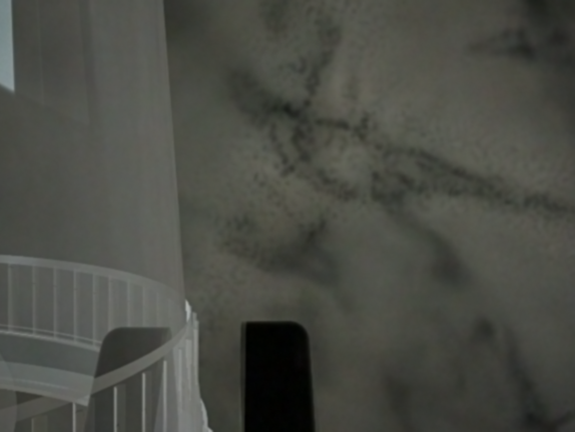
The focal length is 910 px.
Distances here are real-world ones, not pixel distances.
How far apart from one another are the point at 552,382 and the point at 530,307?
0.063 feet

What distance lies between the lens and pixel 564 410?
0.730 feet

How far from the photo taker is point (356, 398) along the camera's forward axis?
21.5 centimetres

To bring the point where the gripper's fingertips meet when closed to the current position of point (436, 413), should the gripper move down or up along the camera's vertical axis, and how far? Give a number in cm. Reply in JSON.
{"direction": "down", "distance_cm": 2.8}

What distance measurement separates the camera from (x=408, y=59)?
213 mm

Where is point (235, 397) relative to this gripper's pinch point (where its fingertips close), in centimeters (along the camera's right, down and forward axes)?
(-0.3, 2.3, 11.2)

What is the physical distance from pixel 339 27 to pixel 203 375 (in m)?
0.09

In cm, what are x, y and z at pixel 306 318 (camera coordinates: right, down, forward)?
(0.5, 2.4, 21.2)

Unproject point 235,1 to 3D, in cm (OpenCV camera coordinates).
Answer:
(-1.2, -4.9, 20.6)

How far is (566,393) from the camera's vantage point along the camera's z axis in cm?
22.2

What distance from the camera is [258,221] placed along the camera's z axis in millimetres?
209

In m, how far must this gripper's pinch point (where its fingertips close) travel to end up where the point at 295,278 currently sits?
0.11

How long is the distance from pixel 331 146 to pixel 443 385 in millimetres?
63

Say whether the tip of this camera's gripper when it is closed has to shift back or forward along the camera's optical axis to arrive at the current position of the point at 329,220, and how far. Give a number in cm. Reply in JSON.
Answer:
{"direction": "forward", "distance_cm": 11.3}

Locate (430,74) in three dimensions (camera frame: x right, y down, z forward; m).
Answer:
(0.034, -0.033, 0.214)

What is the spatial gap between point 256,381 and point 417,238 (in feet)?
0.44

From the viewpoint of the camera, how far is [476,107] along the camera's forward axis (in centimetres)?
21.6

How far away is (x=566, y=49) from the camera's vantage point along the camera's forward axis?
21.8cm

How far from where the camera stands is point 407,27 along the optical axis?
212 millimetres

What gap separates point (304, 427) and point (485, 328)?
146 millimetres

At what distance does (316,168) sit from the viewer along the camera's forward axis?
0.692 ft

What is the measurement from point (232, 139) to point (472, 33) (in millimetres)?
62
